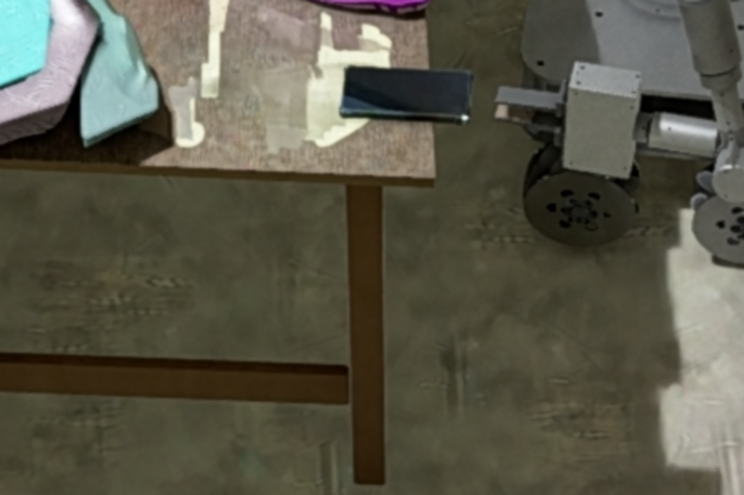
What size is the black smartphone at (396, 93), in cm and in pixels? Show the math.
Actual size ~ 16.1 cm
Edges: (342, 90), (470, 98)
Size in pixels = sqrt((470 - 342)**2 + (98 - 90)**2) = 128 px
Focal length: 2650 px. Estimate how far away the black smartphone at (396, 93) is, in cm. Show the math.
Distance = focal length * actual size / size in pixels = 2650 * 16.1 / 128 = 333.3 cm
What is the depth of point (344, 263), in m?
4.217
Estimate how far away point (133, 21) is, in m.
3.445
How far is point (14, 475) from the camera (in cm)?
398.7
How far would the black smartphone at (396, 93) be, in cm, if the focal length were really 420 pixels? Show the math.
Distance = focal length * actual size / size in pixels = 420 * 16.1 / 128 = 52.8 cm
